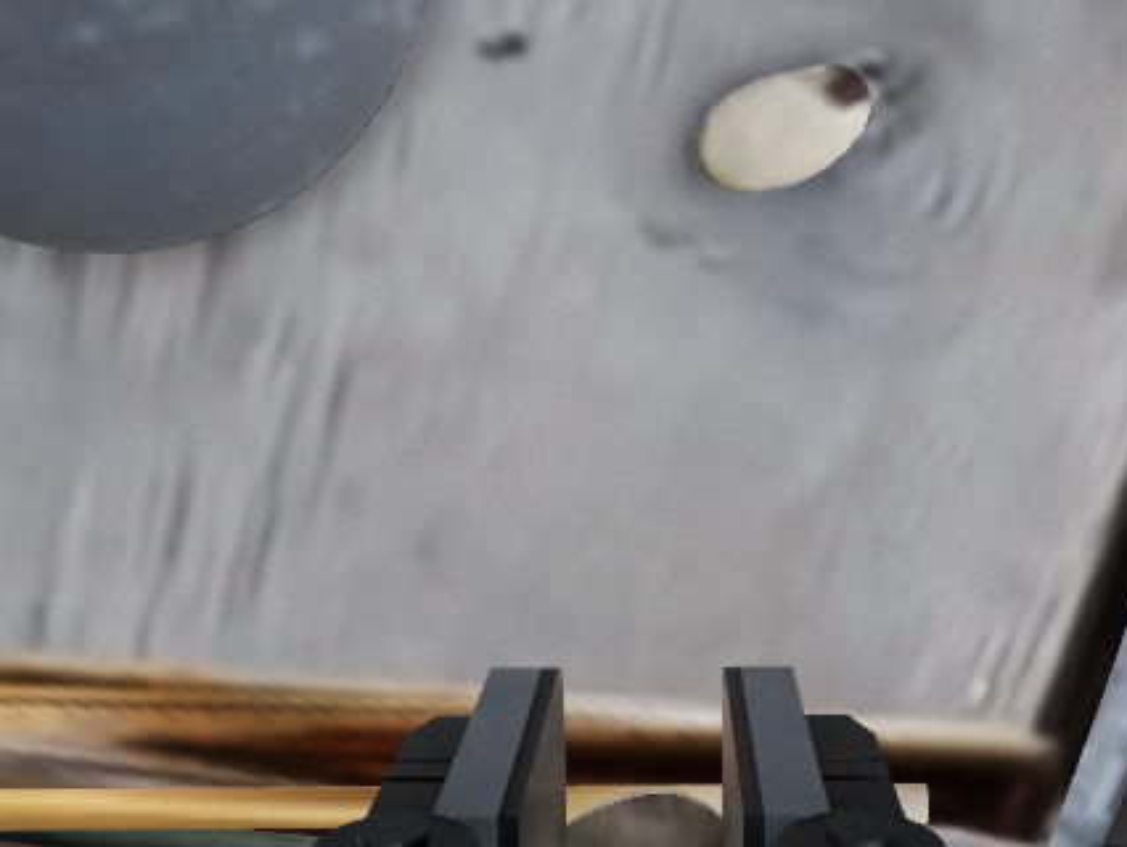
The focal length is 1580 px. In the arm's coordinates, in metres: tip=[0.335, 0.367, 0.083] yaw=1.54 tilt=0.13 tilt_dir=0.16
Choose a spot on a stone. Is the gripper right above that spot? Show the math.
Stone: at (832, 115)
Spot straight below the gripper: (641, 463)
Error right in the picture ≈ 0.026 m
Error up in the picture ≈ 0.054 m
Picture right, in the arm's axes = (cos(yaw), sin(yaw)) = (cos(1.54), sin(1.54)) = (0.031, 1.000)
Picture up, in the arm's axes = (-sin(yaw), cos(yaw)) = (-1.000, 0.031)
Move = error right × picture right + error up × picture up = 0.026 × (0.031, 1.000) + 0.054 × (-1.000, 0.031) = (-0.053, 0.028) m
Goal = tip + move = (0.335, 0.367) + (-0.053, 0.028) = (0.282, 0.395) m
Distance to move = √((-0.053)² + 0.028²) = 0.060 m
Lined up (within 0.02 m)? 0.060 ≥ 0.02, so no
